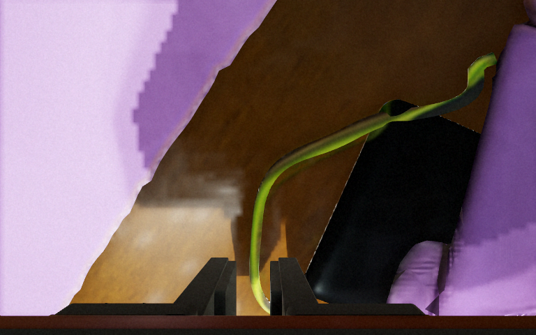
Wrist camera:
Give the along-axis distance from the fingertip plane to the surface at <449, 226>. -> 0.8 cm
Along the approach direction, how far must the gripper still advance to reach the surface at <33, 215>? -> 1.5 cm
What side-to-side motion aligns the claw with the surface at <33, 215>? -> 9.0 cm to the left
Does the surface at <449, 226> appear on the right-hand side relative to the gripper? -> Yes
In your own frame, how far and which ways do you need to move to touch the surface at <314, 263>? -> 2.5 cm to the right; 0.8 cm up; 1.8 cm forward
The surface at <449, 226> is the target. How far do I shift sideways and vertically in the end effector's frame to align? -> 7.6 cm to the right; 2.5 cm up
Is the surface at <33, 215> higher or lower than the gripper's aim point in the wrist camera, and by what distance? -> 2.8 cm up
